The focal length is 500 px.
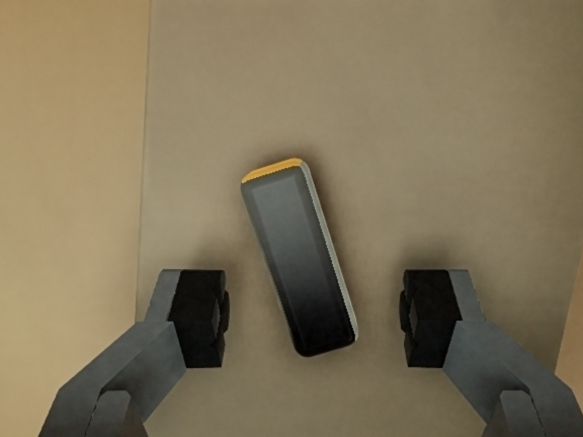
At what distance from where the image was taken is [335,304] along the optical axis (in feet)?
0.419

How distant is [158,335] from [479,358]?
0.216ft

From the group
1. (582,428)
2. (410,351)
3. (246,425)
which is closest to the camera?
(582,428)

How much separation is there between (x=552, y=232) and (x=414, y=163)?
4.5cm

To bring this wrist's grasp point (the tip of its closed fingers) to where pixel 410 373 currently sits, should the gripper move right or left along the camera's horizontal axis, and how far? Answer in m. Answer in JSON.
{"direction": "right", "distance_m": 0.030}

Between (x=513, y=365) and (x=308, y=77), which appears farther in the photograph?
(x=308, y=77)

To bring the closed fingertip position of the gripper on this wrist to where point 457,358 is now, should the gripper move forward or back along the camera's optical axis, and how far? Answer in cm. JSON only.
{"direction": "back", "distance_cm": 1.8}

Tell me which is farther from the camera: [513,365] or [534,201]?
[534,201]

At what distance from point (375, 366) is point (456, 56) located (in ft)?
0.301

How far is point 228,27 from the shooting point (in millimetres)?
132

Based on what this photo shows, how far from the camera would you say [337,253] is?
0.468ft

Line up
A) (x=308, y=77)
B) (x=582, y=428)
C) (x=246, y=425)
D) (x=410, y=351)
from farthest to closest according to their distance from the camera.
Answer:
(x=246, y=425) > (x=308, y=77) > (x=410, y=351) > (x=582, y=428)

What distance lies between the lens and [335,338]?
12.9 centimetres

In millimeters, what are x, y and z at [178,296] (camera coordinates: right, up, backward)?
(-25, -17, -111)

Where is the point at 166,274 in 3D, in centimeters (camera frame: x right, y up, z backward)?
(-2.9, -1.3, -11.7)

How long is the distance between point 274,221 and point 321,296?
2.3 cm

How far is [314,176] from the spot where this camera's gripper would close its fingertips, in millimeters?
31

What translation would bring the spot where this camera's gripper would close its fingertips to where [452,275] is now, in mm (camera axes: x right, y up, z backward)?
(32, 3, 12)

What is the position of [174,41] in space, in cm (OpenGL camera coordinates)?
(-3.1, 4.7, -13.3)

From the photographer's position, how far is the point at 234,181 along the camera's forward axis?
140 mm

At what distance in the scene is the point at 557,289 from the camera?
14.2cm

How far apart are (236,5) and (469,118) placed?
69 mm

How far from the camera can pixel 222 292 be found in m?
0.118

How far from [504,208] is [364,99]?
0.050 metres

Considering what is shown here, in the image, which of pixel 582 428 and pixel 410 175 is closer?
pixel 582 428

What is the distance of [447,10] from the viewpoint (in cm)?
12.9

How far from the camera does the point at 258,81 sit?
0.135 meters
